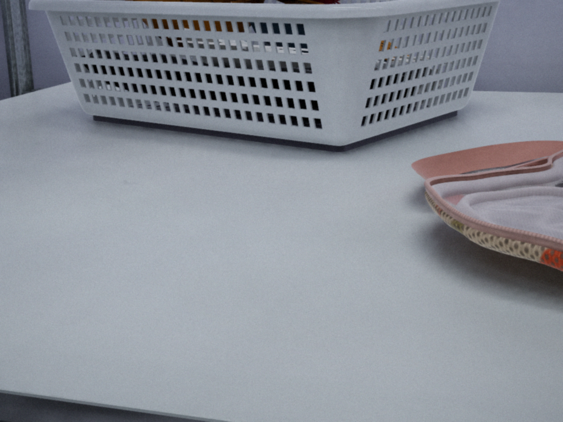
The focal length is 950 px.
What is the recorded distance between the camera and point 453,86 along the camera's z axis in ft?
2.485

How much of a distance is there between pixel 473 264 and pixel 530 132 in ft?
1.053

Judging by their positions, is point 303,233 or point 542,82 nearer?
point 303,233

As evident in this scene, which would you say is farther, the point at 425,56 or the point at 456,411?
the point at 425,56

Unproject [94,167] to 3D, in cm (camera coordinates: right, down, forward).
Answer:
(-12.8, -3.0, 64.4)

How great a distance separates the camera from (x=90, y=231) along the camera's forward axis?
0.497 metres

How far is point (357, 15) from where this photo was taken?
60.0 cm

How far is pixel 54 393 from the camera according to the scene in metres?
0.315

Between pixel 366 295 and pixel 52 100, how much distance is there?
24.63 inches

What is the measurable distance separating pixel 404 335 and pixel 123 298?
0.122 meters

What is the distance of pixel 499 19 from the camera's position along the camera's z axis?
2.990 feet

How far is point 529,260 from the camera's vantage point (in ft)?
1.422

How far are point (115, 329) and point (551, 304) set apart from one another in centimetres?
17.4

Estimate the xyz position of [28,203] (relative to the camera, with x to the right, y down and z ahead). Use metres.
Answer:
(-0.149, -0.005, 0.556)

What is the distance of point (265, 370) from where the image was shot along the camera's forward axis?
1.075 feet

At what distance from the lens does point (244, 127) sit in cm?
70.5

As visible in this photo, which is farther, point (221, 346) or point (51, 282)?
point (51, 282)
